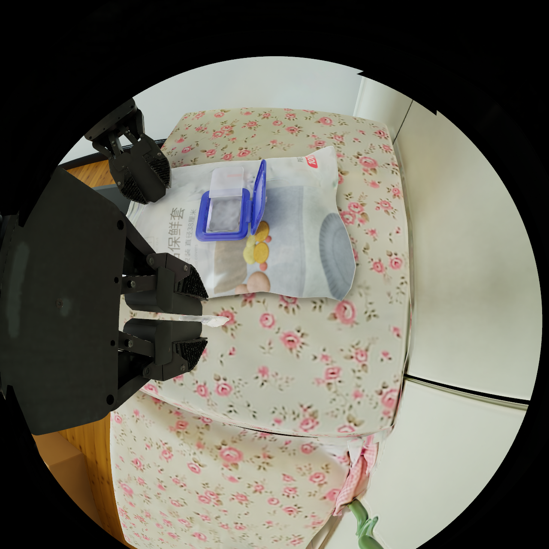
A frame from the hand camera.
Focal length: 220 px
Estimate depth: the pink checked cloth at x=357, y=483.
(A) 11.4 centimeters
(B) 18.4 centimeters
B
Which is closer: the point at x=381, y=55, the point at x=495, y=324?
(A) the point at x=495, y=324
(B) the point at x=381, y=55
B
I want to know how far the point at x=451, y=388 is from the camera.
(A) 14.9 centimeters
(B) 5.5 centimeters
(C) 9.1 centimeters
A
